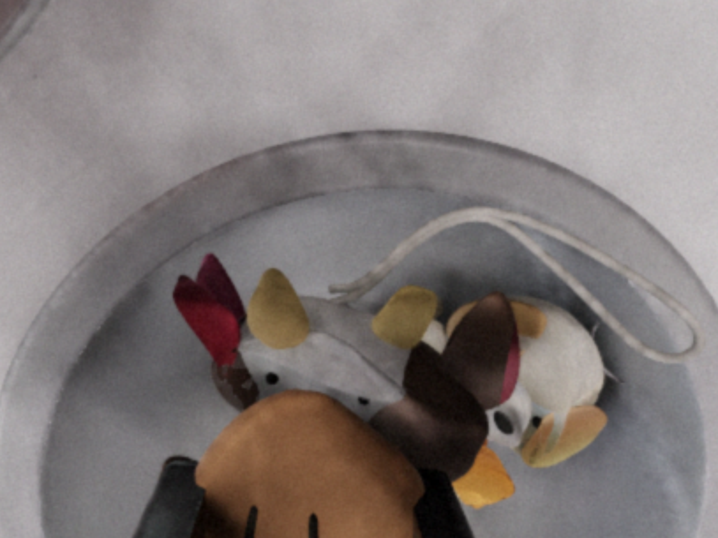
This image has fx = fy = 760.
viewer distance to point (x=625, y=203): 15.3 cm
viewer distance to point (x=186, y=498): 9.6 cm
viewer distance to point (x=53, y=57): 13.3 cm
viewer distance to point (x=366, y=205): 18.7 cm
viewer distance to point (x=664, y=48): 14.4 cm
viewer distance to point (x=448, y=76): 14.2 cm
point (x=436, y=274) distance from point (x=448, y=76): 8.0 cm
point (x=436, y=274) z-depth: 21.2 cm
